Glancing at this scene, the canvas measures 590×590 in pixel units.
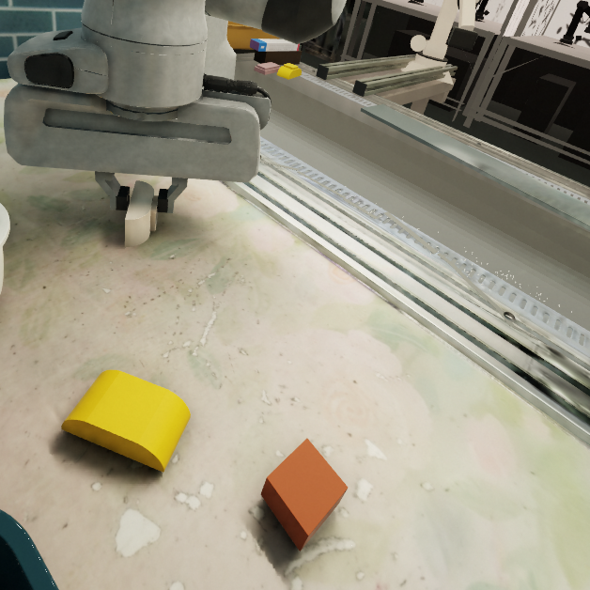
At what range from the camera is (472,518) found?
291mm

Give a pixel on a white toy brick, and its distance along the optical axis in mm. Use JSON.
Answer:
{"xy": [146, 217], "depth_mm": 355}

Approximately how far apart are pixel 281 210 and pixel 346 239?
0.264 feet

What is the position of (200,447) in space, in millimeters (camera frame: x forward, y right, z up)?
(279, -57, -76)

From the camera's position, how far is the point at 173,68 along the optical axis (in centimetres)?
24.3

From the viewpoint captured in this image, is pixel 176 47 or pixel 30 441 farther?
pixel 30 441

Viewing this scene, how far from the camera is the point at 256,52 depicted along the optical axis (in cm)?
82.6

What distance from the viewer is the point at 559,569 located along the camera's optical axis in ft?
0.93

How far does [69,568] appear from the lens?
234 mm

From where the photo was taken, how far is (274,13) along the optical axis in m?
0.26

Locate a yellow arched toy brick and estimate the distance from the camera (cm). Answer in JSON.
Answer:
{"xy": [148, 411], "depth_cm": 25.9}

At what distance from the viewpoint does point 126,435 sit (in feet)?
0.82

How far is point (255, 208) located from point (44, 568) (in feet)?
1.11

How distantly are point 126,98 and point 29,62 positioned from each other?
65 millimetres

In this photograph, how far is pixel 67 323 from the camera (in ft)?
1.01

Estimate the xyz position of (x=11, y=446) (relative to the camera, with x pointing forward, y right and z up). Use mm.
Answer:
(256, -156, -69)

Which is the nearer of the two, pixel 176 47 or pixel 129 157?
pixel 176 47

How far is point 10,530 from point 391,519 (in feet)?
0.62
